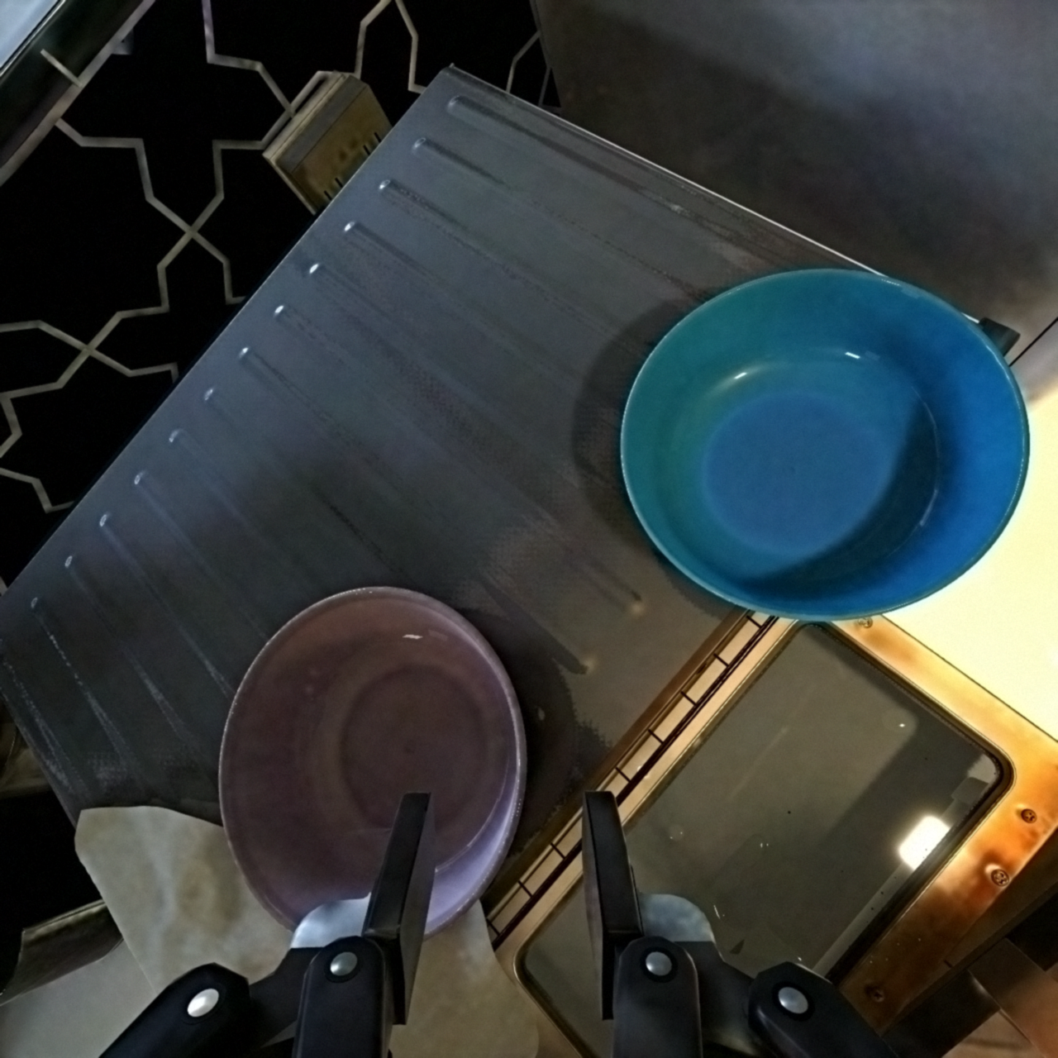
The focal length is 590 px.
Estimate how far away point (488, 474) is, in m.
0.26
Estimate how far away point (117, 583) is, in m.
0.30
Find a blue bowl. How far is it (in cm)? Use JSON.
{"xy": [817, 432], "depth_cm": 22.0}
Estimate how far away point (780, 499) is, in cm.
21.9
